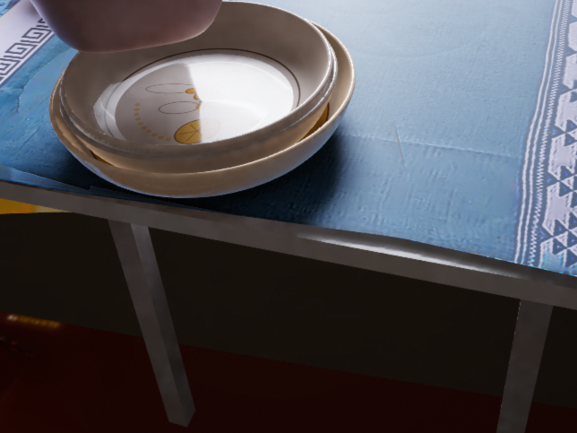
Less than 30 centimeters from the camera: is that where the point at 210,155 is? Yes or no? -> No
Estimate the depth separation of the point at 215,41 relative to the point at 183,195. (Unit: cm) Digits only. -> 12.4
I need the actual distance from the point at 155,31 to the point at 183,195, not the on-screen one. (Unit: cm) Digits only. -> 10.6
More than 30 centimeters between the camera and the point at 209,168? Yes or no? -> Yes
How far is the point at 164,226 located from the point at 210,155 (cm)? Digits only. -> 6.7
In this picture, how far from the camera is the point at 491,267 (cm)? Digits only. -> 43.8
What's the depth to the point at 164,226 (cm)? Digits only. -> 50.1
